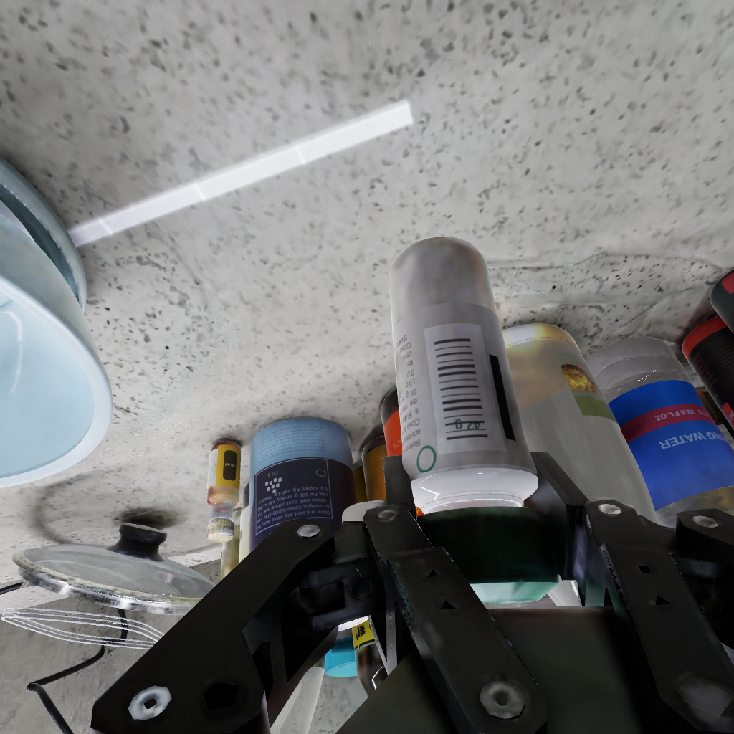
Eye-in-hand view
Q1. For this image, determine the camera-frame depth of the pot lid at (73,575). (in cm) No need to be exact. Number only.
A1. 40

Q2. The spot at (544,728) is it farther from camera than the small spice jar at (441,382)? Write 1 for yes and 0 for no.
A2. 0

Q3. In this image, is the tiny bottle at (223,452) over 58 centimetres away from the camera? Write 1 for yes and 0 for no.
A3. 0

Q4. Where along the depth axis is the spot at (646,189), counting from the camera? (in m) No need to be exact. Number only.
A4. 0.28

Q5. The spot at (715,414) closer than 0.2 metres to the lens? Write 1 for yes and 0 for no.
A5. 0

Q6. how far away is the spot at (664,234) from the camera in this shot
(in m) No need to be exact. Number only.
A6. 0.30

